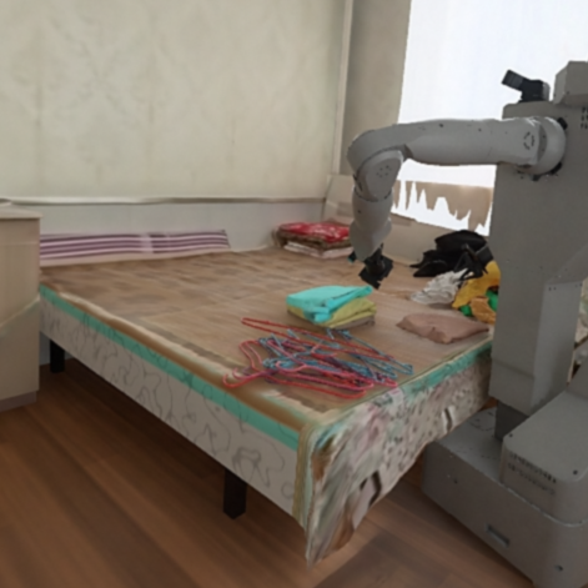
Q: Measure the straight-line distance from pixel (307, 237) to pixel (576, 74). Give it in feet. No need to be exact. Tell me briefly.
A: 7 ft or so.
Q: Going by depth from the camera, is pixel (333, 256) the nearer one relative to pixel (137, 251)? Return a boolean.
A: False
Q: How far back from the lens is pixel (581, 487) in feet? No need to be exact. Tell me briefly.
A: Roughly 4 ft.
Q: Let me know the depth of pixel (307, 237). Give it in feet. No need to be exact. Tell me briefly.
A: Roughly 10 ft.
